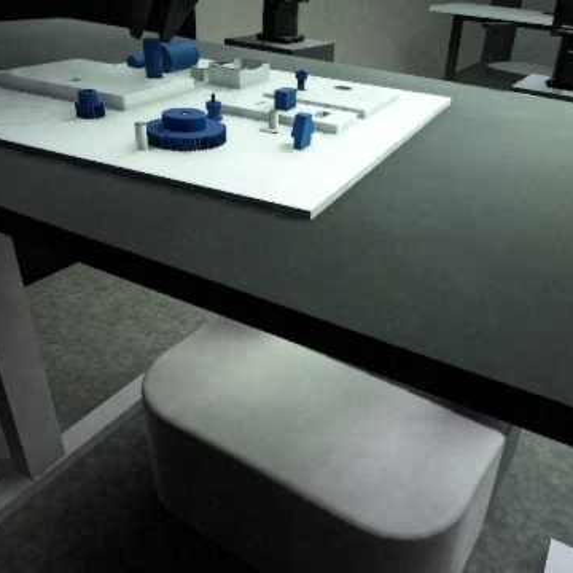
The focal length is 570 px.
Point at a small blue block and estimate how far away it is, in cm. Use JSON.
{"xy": [301, 123], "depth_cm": 43.1}
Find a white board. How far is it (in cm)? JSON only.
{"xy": [261, 179], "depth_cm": 37.9}
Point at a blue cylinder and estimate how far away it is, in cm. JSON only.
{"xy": [150, 56], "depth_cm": 54.6}
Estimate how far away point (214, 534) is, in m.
1.034
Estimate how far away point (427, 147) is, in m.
0.496
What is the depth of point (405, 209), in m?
0.370
